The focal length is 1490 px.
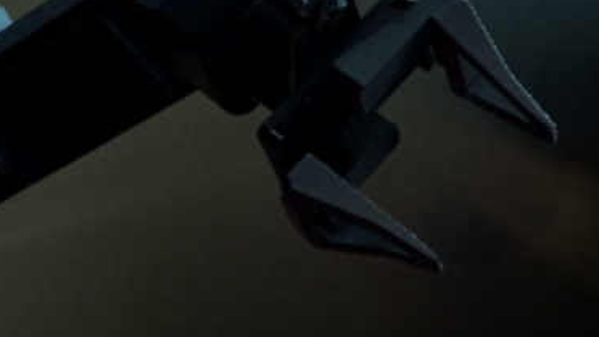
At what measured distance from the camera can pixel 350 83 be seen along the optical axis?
700mm

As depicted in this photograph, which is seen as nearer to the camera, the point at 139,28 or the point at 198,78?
the point at 198,78

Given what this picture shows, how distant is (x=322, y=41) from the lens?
70.1cm

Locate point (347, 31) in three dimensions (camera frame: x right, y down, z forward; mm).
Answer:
(23, -65, 712)

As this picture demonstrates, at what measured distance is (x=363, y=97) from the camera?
701mm

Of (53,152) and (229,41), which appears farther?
(53,152)

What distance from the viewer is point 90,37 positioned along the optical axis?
81.6 cm

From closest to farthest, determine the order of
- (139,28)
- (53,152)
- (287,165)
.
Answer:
(287,165) < (139,28) < (53,152)

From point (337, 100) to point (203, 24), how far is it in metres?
0.077

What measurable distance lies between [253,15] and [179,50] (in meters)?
0.045

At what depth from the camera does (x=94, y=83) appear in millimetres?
835

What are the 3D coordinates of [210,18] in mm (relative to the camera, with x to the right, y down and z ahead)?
(-44, -74, 744)

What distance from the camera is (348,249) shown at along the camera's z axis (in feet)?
2.362

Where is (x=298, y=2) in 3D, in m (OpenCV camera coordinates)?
(0.000, -0.072, 0.646)

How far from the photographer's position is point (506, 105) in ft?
2.376

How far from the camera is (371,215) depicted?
0.680m

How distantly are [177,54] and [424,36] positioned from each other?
12.8cm

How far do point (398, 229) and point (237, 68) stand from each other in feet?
0.411

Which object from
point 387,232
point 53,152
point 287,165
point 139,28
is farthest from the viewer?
point 53,152

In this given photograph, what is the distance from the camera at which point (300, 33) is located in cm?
67.7

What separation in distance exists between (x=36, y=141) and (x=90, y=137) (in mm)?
34

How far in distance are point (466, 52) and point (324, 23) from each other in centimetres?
8.4

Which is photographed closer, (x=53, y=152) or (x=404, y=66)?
(x=404, y=66)
